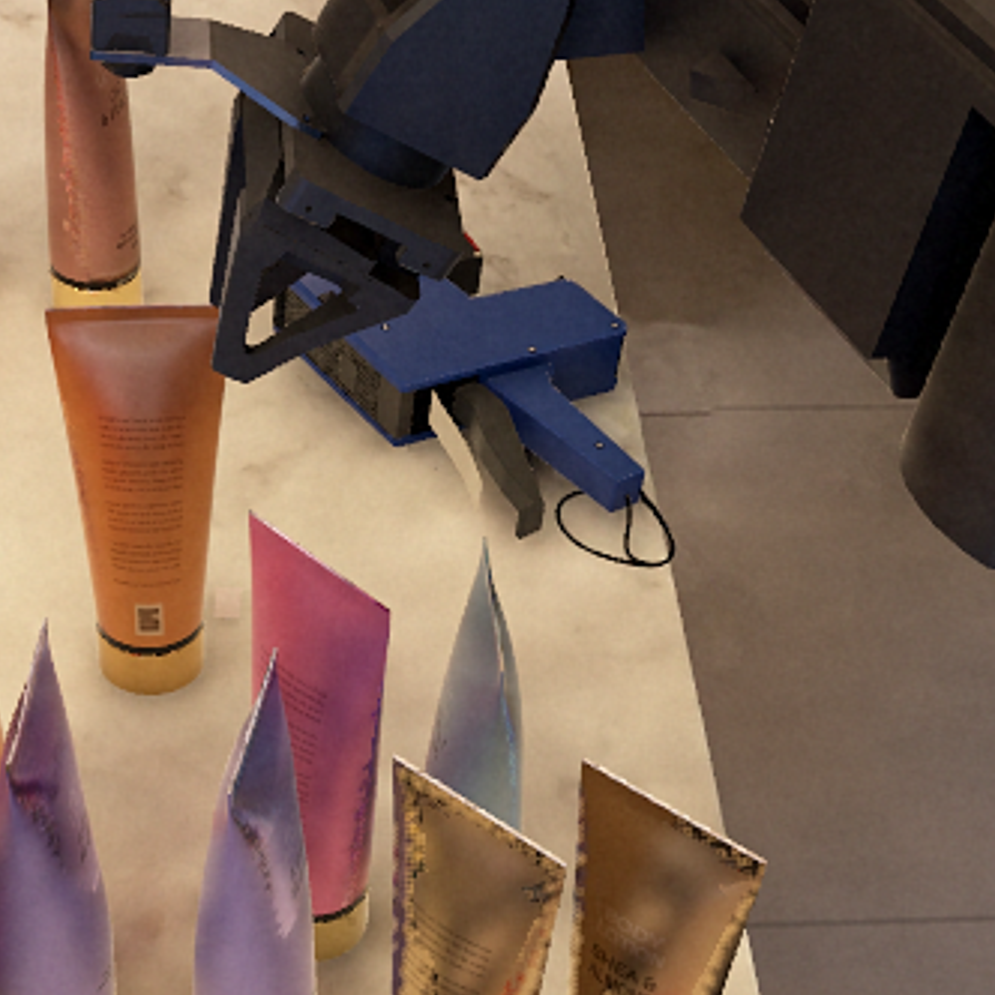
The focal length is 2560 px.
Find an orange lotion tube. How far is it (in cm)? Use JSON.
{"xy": [124, 451], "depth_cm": 105.1}
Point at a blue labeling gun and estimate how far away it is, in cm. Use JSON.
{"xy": [552, 334], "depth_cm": 128.2}
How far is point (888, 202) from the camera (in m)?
0.67
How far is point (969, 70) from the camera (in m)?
0.64
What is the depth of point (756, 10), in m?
0.72
